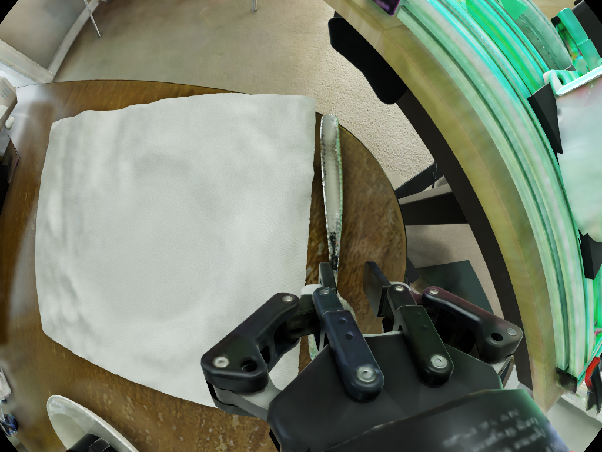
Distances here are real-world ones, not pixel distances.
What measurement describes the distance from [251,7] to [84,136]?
1.39 metres

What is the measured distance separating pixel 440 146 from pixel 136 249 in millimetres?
309

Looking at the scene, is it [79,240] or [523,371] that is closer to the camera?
[79,240]

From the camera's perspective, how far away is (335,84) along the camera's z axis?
994 mm

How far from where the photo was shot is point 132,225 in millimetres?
192

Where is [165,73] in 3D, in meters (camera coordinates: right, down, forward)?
(-0.703, -0.792, 0.993)

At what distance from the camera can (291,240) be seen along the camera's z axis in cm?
18.9

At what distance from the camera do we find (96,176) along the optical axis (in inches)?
7.39

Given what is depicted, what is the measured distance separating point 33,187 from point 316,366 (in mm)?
397

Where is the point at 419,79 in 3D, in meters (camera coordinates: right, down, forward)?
(0.099, -0.122, 0.167)

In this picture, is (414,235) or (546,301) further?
(414,235)

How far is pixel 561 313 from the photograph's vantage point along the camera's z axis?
0.456ft

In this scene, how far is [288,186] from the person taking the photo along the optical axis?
0.618 feet

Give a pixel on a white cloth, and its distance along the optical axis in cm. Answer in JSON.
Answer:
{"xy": [170, 266], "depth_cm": 19.1}

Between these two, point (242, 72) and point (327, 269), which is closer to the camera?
point (327, 269)

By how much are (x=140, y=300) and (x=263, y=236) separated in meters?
0.13

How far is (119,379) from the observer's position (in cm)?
18.9

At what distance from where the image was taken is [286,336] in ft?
0.37

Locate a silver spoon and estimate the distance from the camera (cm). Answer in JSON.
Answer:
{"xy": [334, 148], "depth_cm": 19.1}
